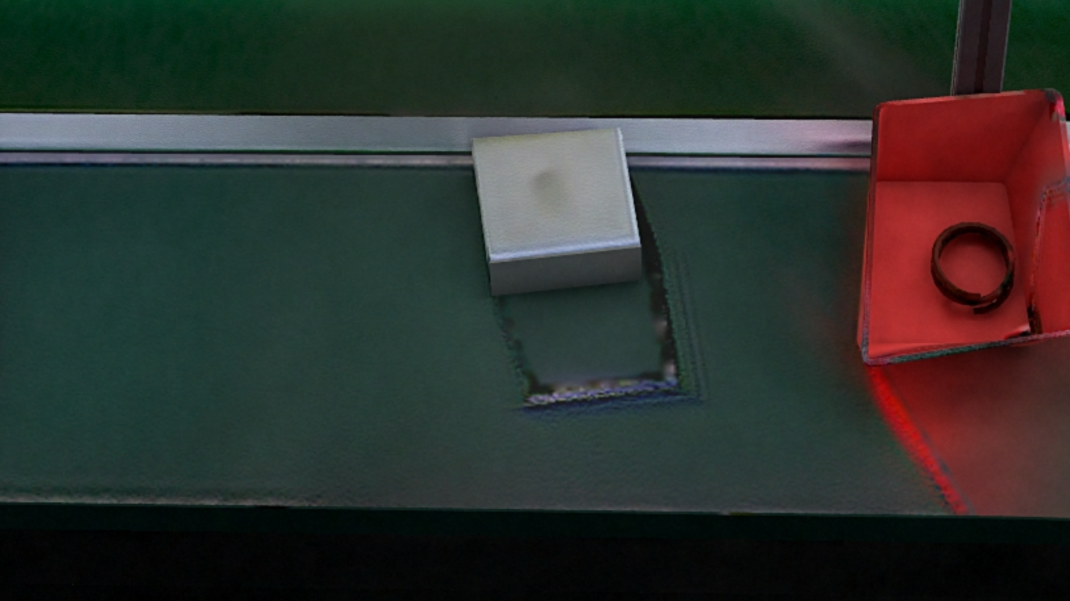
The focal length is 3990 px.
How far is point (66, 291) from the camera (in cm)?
316.8
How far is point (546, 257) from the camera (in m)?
3.114
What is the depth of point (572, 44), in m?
3.313
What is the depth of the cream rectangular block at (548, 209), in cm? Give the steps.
Physical span ≈ 12.1 cm
Edges: (481, 217), (633, 201)
Span in pixels = √((633 - 481)² + (217 - 201)²) = 153 px
Depth = focal length × physical span / span in pixels = 3990 × 12.1 / 153 = 315.5 cm
